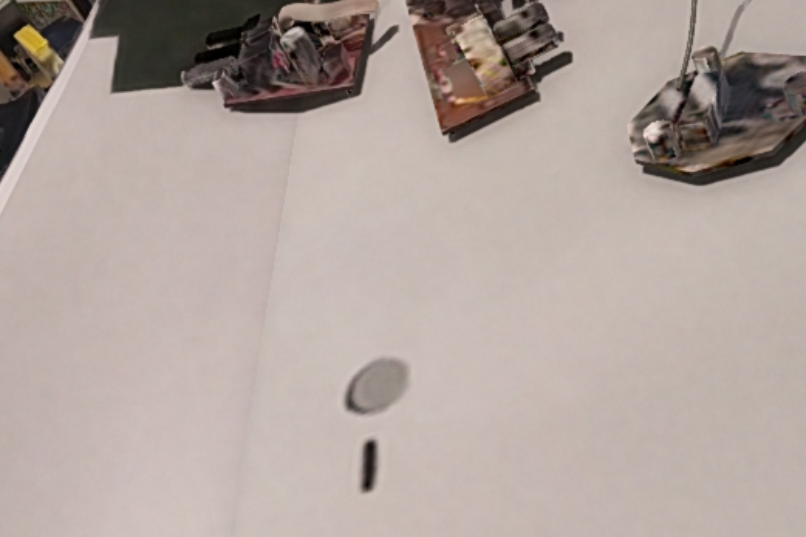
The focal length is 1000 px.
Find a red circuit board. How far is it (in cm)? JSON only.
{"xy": [328, 45], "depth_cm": 38.6}
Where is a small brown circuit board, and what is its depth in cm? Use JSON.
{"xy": [475, 36], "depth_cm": 30.9}
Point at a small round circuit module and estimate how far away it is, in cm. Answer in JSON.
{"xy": [721, 93], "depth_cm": 24.0}
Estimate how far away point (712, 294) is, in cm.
21.1
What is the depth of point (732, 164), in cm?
22.9
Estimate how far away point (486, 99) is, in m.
0.304
